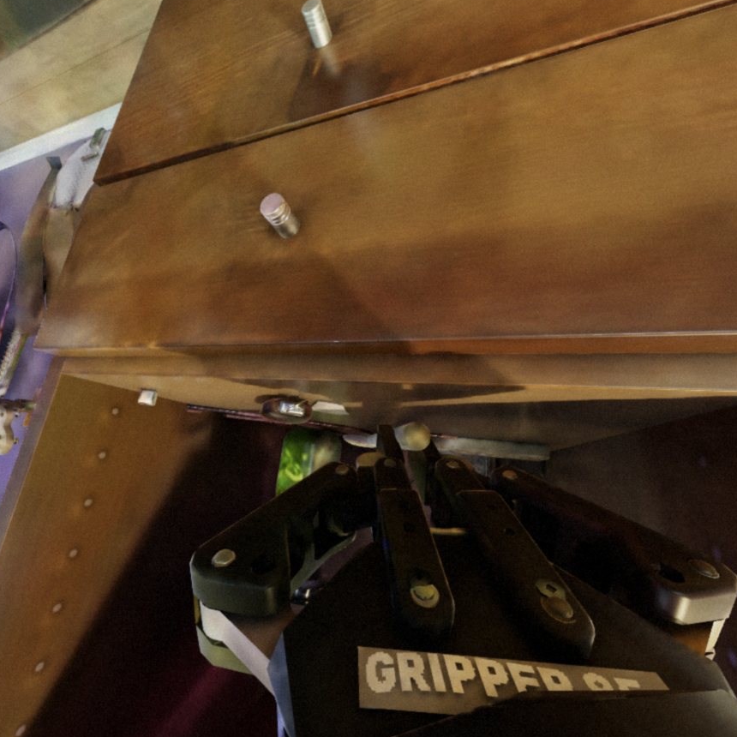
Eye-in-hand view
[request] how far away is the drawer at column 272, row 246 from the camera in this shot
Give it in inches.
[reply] Its depth is about 6.1 in.
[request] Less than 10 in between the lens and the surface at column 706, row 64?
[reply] Yes
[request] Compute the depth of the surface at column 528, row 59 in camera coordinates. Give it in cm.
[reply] Looks like 14.4 cm.
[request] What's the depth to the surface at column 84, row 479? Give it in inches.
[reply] About 8.4 in.
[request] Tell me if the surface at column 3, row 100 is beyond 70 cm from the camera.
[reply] Yes
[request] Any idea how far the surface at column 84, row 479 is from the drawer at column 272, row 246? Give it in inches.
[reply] 8.3 in or so.
